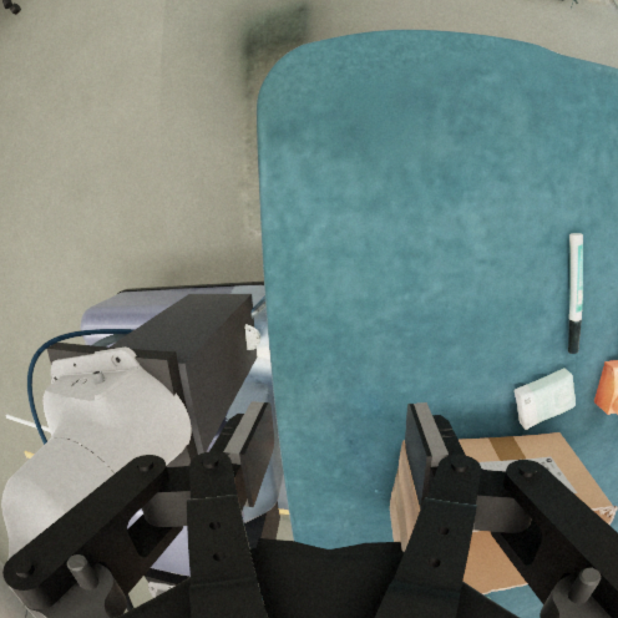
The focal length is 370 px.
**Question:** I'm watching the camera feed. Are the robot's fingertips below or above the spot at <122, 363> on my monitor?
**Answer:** Below

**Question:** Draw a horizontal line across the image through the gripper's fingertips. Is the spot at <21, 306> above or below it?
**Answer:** Above

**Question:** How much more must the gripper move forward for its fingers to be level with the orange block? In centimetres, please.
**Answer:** 23.7 cm

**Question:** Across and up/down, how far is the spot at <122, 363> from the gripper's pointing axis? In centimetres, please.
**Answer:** Left 26.7 cm, then down 8.3 cm

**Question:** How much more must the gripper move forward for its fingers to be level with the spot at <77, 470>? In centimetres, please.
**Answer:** 8.2 cm

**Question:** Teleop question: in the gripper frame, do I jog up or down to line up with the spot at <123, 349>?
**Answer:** Down

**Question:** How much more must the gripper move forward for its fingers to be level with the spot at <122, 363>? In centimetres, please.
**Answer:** 23.8 cm

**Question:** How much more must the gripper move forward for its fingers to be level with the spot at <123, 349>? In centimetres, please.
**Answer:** 24.1 cm

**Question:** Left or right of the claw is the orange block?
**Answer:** Right

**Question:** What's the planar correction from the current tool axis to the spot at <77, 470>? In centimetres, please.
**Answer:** Left 23.2 cm, then down 12.4 cm

